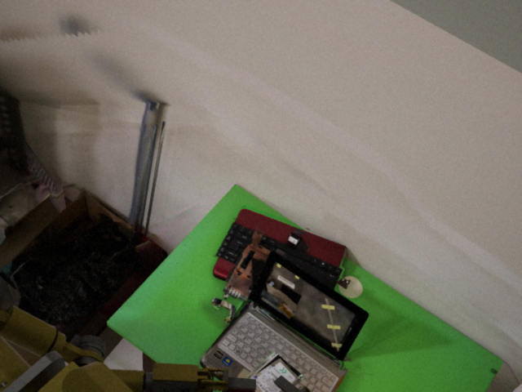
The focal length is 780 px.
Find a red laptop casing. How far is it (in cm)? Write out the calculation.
Position in the image: (280, 233)
Opposite edges: (239, 212), (342, 257)
Size in pixels = sqrt((342 - 239)^2 + (257 - 212)^2) = 112 px
Real size: about 28.8 cm
Distance from the camera = focal length * real size / size in pixels = 780 * 28.8 / 112 = 200.6 cm
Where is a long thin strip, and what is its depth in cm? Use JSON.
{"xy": [153, 145], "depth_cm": 211.3}
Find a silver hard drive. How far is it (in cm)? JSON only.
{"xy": [263, 380], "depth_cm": 165.7}
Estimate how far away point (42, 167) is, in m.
2.69
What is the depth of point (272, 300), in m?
1.86
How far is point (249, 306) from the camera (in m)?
1.87
